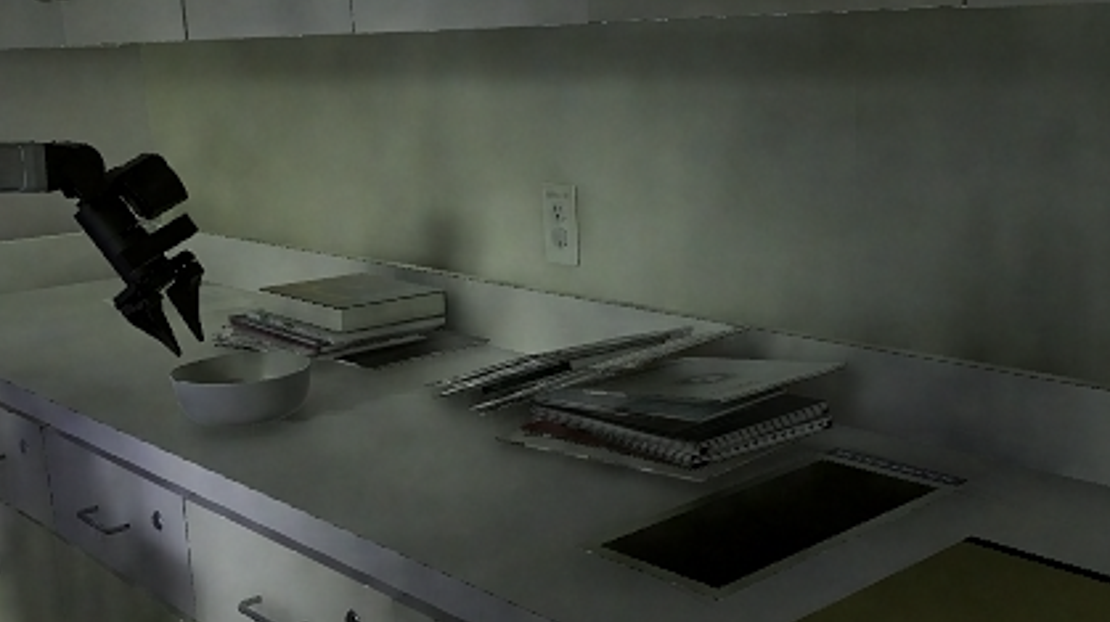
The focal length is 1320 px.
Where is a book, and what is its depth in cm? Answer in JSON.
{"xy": [369, 297], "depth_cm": 203.6}
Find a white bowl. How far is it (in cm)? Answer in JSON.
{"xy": [260, 377], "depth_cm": 175.5}
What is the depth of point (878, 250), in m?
1.523
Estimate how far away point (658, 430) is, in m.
1.430
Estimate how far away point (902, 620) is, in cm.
104.6
